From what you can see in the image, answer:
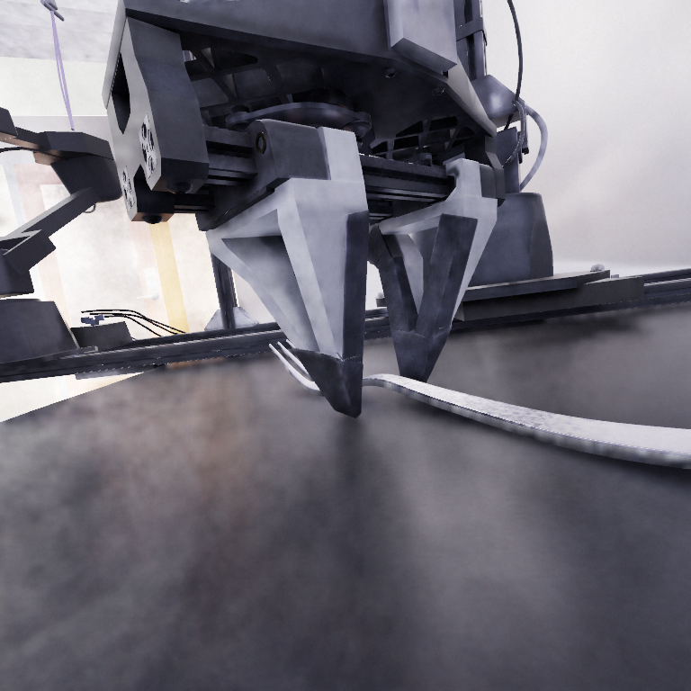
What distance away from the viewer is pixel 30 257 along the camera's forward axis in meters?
0.387

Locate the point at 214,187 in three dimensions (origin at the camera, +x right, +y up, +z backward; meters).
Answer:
(-0.040, 0.049, -0.107)

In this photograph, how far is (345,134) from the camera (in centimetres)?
9.2

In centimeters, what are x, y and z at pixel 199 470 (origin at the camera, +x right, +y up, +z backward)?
(-4.5, -3.8, -10.7)

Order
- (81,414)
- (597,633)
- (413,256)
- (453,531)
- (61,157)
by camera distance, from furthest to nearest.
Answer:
(61,157) → (81,414) → (413,256) → (453,531) → (597,633)

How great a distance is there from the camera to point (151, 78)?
70 mm

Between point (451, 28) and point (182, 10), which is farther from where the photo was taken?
point (451, 28)

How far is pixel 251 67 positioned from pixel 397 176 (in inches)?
2.20

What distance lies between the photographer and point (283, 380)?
216 millimetres

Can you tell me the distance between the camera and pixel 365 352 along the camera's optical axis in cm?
27.6

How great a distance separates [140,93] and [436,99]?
0.297 ft

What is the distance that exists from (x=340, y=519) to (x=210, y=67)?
0.112 meters

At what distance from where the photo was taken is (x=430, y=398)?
0.123 m

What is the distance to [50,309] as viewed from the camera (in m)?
0.396

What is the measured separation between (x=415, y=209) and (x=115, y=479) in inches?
5.75

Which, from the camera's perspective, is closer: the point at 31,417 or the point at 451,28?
the point at 451,28

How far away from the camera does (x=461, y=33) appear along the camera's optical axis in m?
0.306

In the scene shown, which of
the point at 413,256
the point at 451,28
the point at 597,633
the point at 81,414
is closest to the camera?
the point at 597,633

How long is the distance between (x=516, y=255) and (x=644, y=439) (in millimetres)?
237

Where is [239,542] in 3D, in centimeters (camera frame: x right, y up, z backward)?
(-2.2, -4.0, -7.1)

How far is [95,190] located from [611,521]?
0.697m

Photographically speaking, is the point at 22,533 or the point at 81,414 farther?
the point at 81,414

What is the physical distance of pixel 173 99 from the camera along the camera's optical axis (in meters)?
0.072
